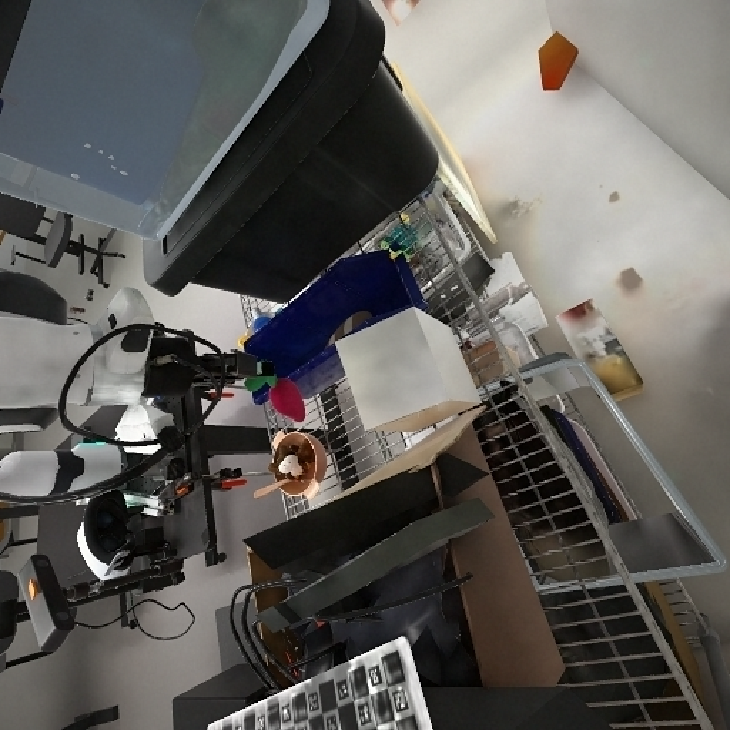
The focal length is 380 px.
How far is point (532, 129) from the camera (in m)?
1.386
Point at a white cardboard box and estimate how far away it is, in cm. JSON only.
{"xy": [408, 357], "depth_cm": 50.7}
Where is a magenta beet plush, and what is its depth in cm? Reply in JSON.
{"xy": [294, 401], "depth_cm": 57.0}
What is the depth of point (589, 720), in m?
0.285
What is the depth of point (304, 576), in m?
0.461
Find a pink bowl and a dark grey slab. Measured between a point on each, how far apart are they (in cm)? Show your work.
Pink bowl: pixel (318, 449), depth ≈ 70.5 cm
Dark grey slab: pixel (459, 521), depth ≈ 35.8 cm
Gap in the image plane ≈ 17.7 cm
Depth gap = 70.5 - 35.8 = 34.7 cm
Straight-line distance = √(gap in the image plane² + depth gap²) = √(17.7² + 34.7²) = 39.0 cm
